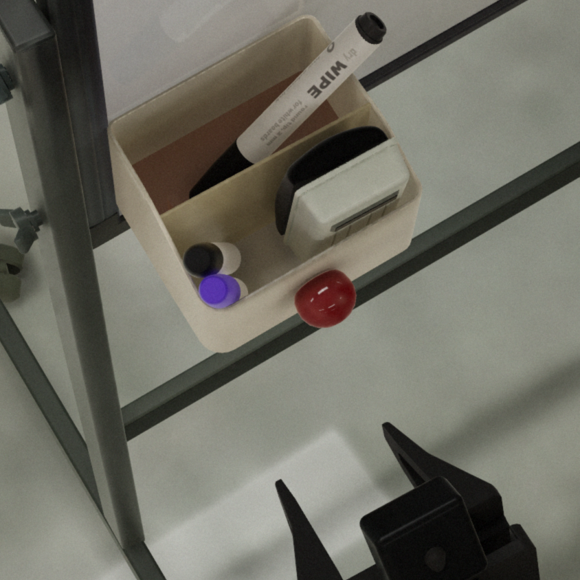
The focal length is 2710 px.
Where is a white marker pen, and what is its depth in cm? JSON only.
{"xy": [367, 41], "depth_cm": 127.4}
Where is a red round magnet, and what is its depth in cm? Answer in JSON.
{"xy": [334, 304], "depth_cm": 131.8}
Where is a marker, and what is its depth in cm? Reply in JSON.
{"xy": [221, 254], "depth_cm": 129.8}
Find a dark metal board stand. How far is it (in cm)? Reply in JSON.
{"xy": [33, 38], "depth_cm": 112.8}
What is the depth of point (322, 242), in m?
1.315
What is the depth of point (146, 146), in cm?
135.1
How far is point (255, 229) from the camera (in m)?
1.386
